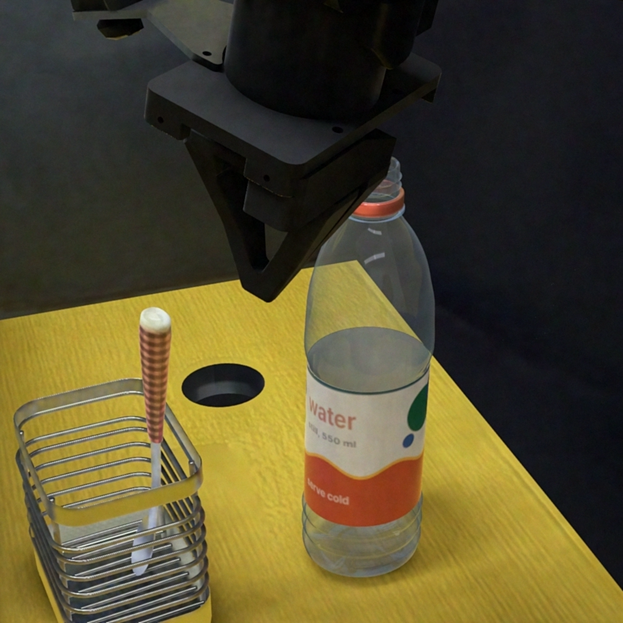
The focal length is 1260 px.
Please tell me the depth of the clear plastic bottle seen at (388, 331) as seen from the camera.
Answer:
About 598 mm
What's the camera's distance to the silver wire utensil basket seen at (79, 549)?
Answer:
About 580 mm
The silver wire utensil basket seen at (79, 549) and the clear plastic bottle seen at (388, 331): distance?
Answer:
About 176 mm
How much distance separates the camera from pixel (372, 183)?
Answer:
About 464 mm
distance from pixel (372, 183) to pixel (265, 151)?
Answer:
About 67 mm
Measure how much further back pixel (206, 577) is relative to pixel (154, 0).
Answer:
About 158 mm
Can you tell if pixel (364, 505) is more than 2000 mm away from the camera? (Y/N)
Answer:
N
